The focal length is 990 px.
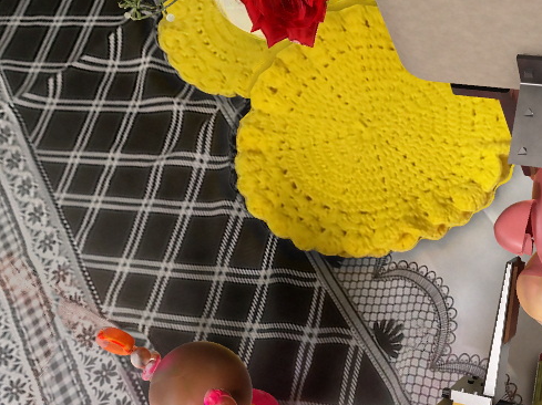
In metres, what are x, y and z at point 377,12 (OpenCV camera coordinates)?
(0.108, -0.192, 1.007)

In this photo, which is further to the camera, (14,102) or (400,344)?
(14,102)

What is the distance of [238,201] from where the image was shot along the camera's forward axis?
3.181 feet

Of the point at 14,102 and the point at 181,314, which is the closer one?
the point at 181,314

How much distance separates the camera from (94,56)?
3.704ft

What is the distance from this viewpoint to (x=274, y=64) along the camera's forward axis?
1017 mm

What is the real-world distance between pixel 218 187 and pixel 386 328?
234mm

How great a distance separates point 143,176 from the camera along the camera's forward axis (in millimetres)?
1022

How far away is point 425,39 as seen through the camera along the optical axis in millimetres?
413

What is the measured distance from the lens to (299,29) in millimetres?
904

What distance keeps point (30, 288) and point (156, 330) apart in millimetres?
156

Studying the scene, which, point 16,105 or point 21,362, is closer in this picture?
point 21,362

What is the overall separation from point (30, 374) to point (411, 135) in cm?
42.9

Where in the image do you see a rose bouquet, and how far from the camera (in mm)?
(286,0), 873 mm

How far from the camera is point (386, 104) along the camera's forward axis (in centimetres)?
95.9

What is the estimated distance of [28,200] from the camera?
3.457 ft

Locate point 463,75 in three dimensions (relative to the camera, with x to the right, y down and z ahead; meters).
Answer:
(0.083, -0.055, 0.430)

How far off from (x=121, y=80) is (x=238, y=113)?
15.8cm
